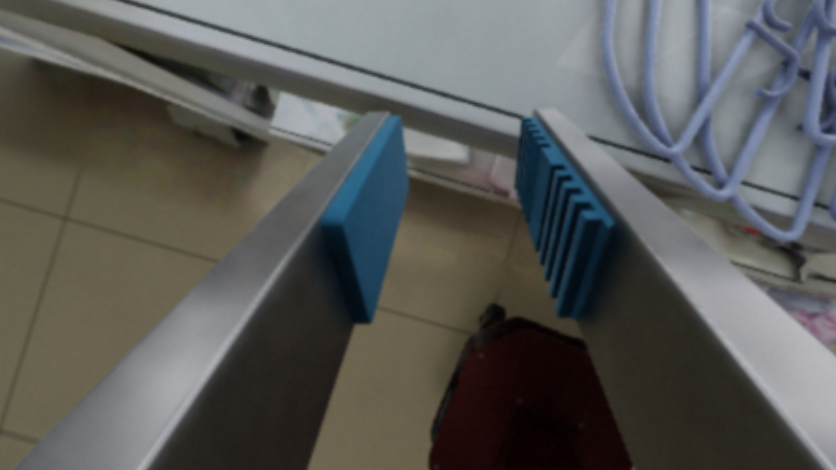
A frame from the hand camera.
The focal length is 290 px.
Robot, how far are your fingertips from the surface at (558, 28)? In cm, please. 11.7
